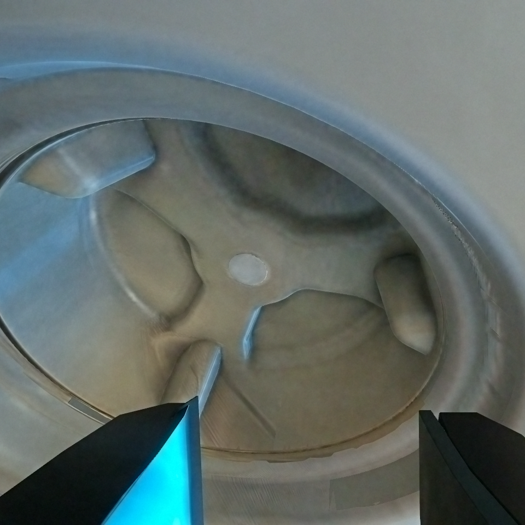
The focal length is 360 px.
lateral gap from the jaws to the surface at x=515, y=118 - Right 0.044 meters
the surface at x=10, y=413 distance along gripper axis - 0.129 meters
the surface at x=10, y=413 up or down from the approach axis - Down
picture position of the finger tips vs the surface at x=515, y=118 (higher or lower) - Lower
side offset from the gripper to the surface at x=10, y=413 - Left 0.171 meters
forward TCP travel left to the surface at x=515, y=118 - 0.017 meters
